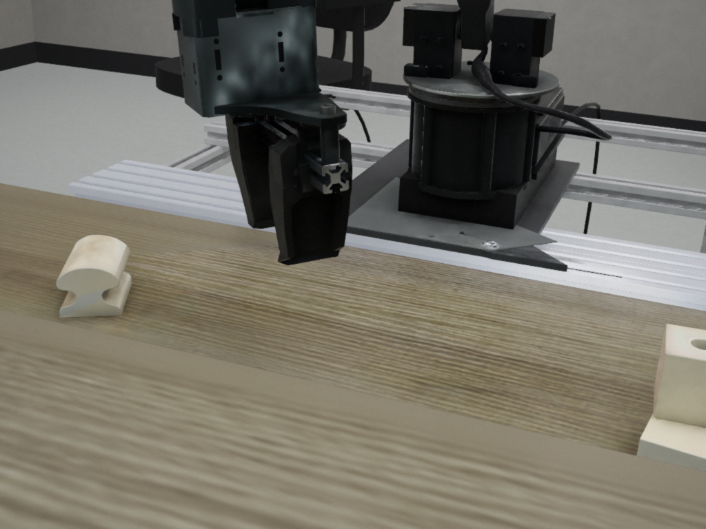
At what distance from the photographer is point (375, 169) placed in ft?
2.583

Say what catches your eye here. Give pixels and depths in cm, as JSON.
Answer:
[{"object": "light wooden block", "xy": [89, 293], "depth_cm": 50.4}]

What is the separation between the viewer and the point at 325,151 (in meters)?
0.325

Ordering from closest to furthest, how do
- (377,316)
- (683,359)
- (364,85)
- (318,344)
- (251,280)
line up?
(683,359) → (318,344) → (377,316) → (251,280) → (364,85)

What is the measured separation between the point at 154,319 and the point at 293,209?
0.185m

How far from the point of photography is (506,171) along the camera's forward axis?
2.166 ft

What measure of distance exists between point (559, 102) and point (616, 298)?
26.4cm

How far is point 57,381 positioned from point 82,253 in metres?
0.343

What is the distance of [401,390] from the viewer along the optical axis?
0.451 metres

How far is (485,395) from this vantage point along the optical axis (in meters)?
0.449

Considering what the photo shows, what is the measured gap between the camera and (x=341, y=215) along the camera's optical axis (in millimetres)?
358

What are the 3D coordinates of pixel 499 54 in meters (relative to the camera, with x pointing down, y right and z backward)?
(-0.144, 0.100, -0.642)

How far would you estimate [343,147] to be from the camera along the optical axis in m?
0.344

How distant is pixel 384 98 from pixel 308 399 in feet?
2.987

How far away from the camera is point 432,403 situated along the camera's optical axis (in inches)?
17.37

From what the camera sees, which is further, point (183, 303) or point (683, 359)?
point (183, 303)

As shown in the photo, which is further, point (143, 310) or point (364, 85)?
point (364, 85)

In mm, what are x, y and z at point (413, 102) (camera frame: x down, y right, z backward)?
(-119, 44, -688)
